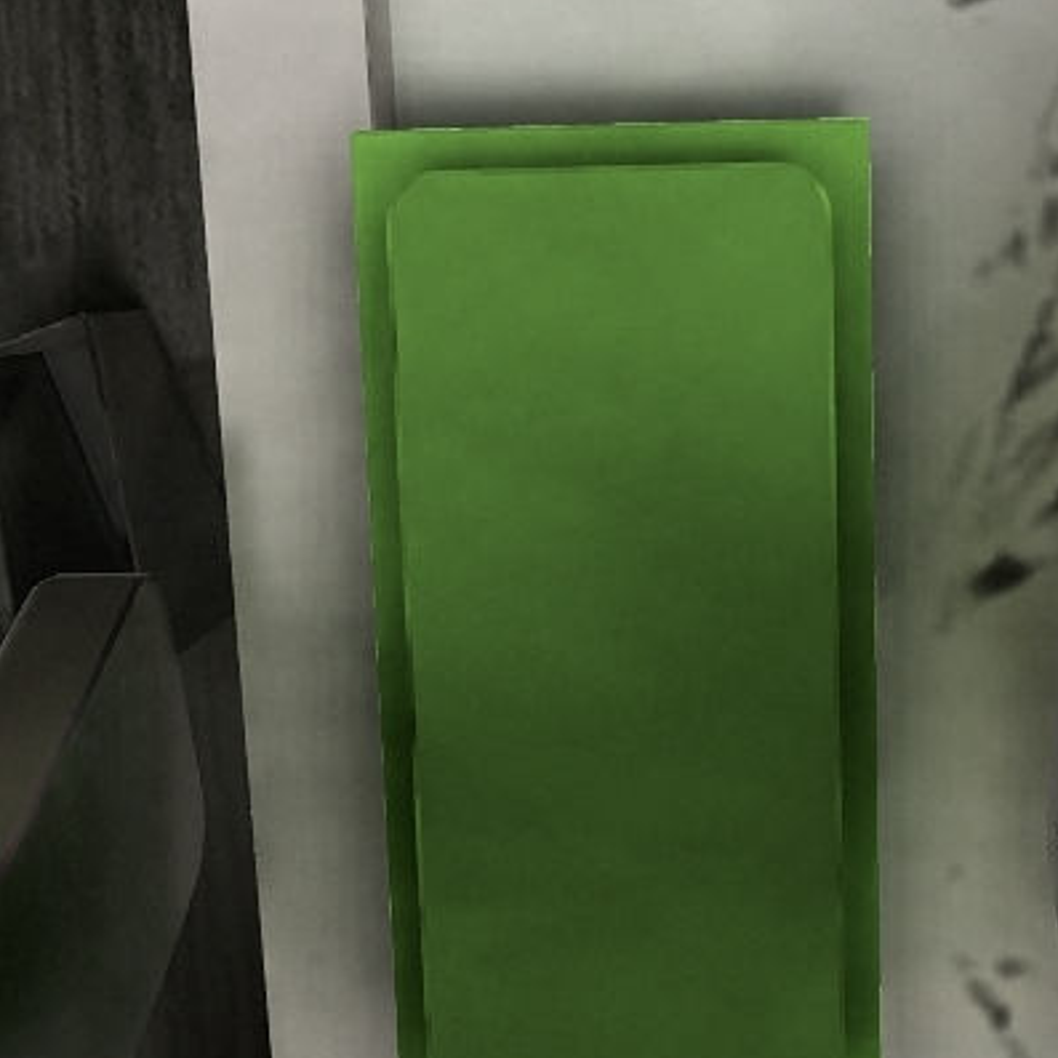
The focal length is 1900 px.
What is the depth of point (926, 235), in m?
0.137
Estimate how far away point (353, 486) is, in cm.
13.7
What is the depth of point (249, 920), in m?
1.600
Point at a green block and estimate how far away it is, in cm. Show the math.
Pixel: (536, 483)
Edge pixels: (375, 625), (876, 611)
Apparent size = √((876 - 375)² + (625 - 611)²) = 501 px
True size ≈ 3.2 cm
Depth = focal length × true size / apparent size = 1900 × 3.2 / 501 = 12.1 cm
